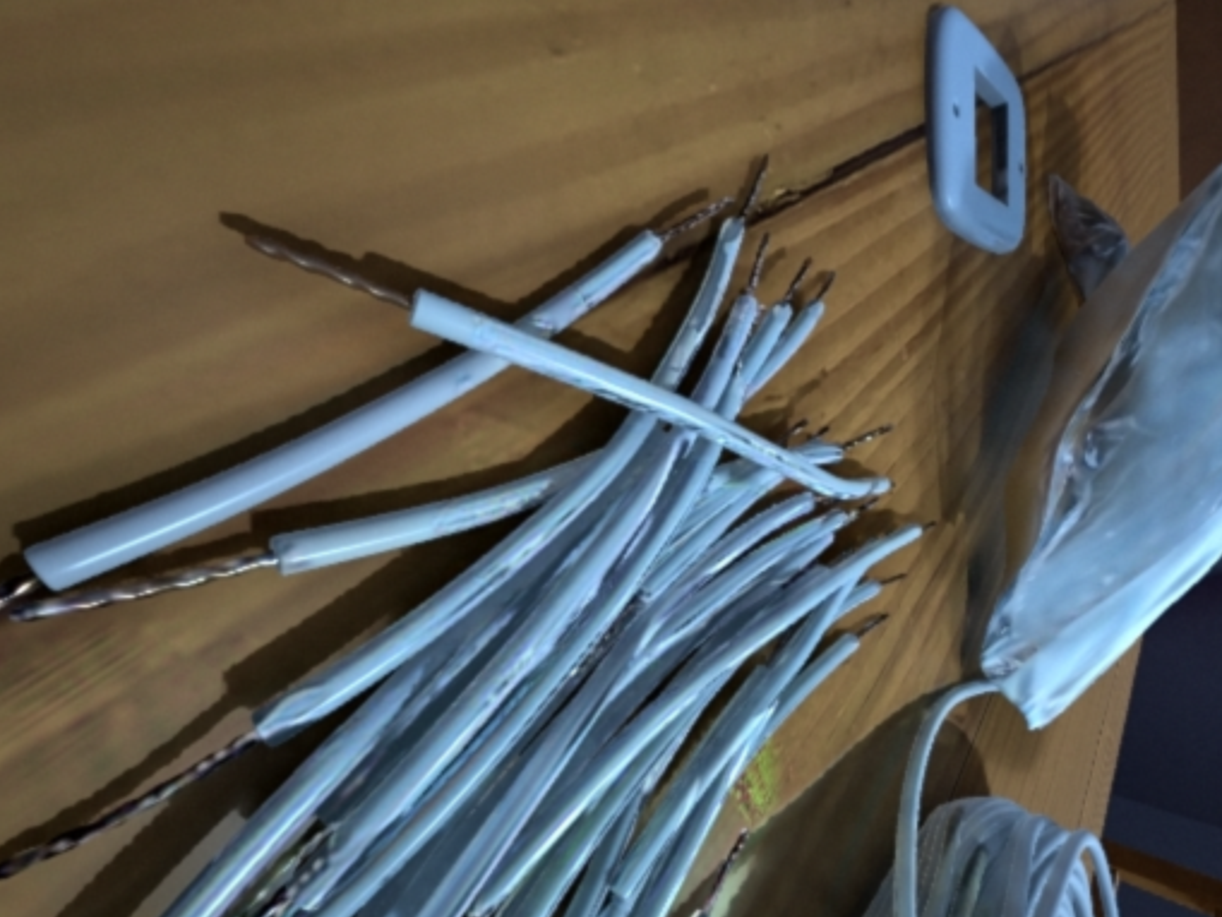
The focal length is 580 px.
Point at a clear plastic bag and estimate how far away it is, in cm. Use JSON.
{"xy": [1182, 368], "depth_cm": 16.6}
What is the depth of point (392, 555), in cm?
7.2
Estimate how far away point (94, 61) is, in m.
0.053
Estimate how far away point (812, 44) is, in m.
0.132
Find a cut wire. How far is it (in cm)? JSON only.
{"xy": [464, 330], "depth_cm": 6.8}
